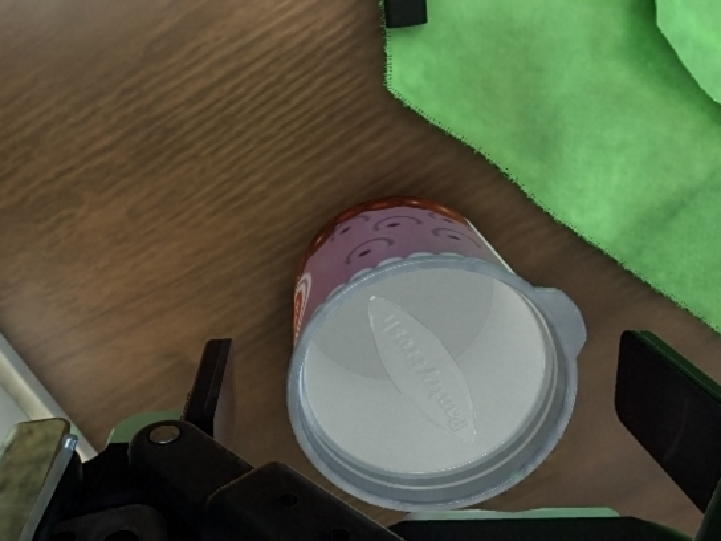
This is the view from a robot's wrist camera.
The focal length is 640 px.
Estimate the camera's range to pixel (31, 295).

19.1 cm.

I need to know which of pixel (681, 267) and pixel (221, 154) is farther from the camera.

Pixel (681, 267).

What's the depth to pixel (106, 451)?

11.1 cm.

Depth reading at pixel (581, 137)?

18.7 cm.

